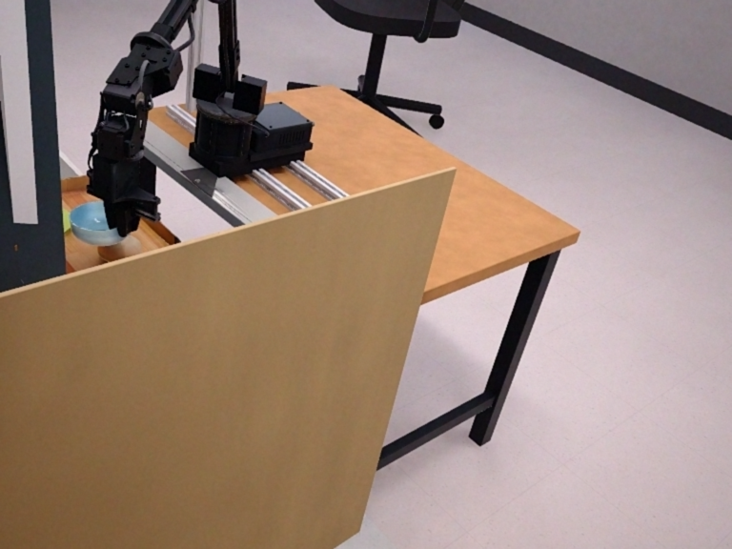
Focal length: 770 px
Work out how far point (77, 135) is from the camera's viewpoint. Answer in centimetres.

roughly 245 cm

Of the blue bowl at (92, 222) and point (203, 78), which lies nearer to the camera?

the blue bowl at (92, 222)

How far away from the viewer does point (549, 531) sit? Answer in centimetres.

roughly 145 cm

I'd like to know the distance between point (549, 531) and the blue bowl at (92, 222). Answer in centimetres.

roughly 101 cm

